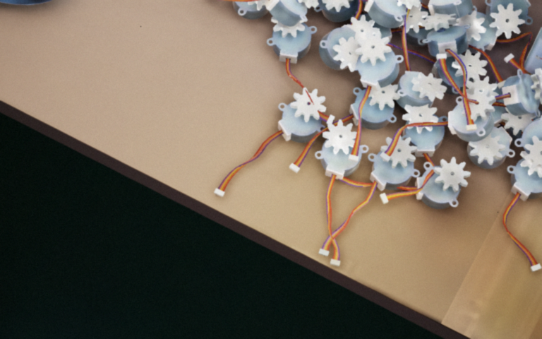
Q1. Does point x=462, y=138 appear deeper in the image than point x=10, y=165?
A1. Nope

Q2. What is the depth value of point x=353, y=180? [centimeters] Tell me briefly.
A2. 126 cm.

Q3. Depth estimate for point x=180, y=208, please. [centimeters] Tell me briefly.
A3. About 204 cm.

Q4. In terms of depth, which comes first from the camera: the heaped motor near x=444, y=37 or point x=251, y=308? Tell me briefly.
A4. Should be the heaped motor near x=444, y=37.

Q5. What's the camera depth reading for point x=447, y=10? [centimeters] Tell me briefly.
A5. Roughly 128 cm from the viewpoint.

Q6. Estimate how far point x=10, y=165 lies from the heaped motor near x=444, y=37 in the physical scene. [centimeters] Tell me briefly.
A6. Straight line: 97 cm.

